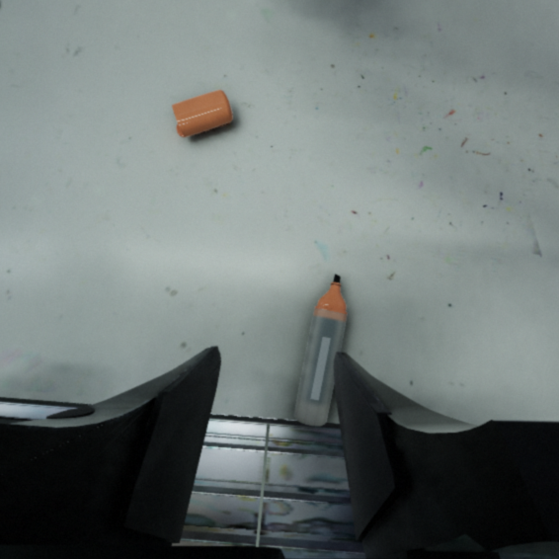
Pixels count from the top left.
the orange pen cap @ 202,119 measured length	41 mm
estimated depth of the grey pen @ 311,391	202 mm
